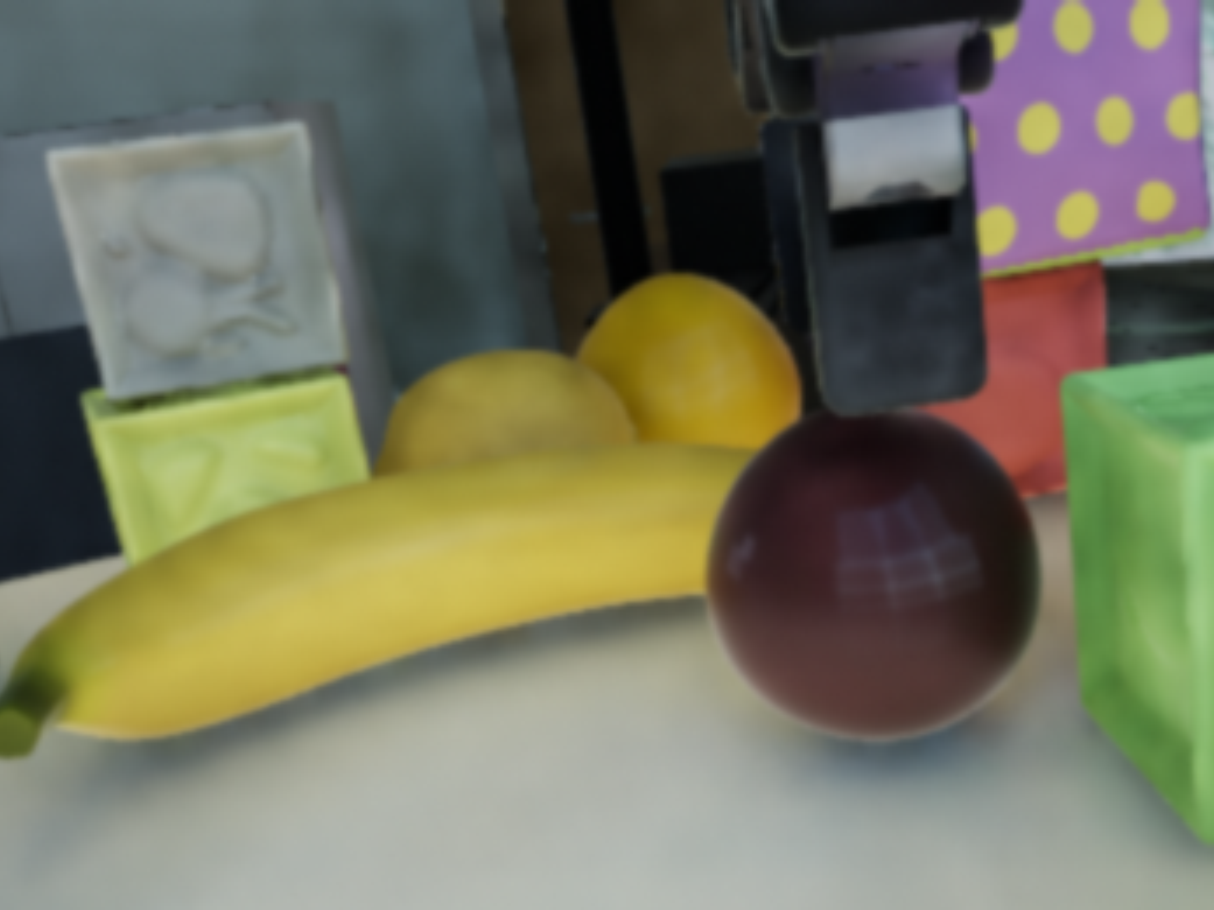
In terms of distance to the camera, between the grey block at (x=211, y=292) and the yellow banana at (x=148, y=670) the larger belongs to the grey block.
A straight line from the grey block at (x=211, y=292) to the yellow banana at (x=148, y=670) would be 11.5 cm long.
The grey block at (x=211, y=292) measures 5.4 cm across.
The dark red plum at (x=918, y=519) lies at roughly 23.4 cm from the camera.
